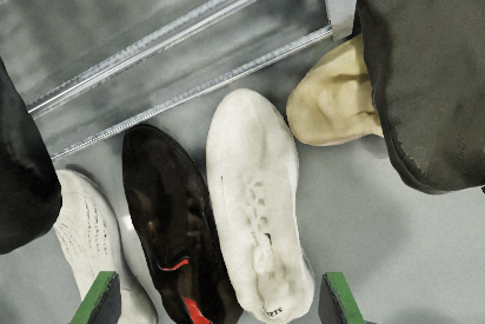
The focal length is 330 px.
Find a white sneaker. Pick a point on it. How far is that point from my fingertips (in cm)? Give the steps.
Where the fingertips would meet: at (221, 272), depth ≈ 15.8 cm
White sneaker: at (274, 285), depth ≈ 34.6 cm
Ahead = object depth - fingertip depth = 34.6 - 15.8 = 18.8 cm
Right of the fingertips ≈ 4.8 cm
Down from the fingertips ≈ 6.4 cm
Straight-line distance = √(ahead² + right² + down²) = √(18.8² + 4.8² + 6.4²) = 20.4 cm
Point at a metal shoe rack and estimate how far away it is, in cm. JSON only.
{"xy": [236, 1], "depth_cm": 14.8}
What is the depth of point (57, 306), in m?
0.532
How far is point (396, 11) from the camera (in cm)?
21.9
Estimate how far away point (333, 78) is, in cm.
28.5
